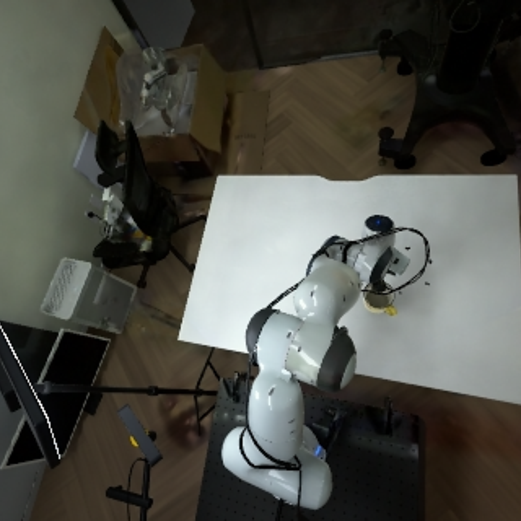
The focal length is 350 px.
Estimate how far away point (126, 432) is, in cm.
216.8
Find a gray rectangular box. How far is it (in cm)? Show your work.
Location: (72, 287)
Edge pixels: (50, 283), (130, 306)
Apparent span = sqrt((130 - 50)^2 + (306 - 283)^2) = 83 px
Physical span: about 53.0 cm
Distance = focal length * physical span / apparent span = 350 * 53.0 / 83 = 223.5 cm
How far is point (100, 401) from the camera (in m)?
2.29
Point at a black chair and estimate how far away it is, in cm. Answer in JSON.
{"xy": [152, 217], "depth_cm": 181.1}
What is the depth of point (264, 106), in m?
2.70
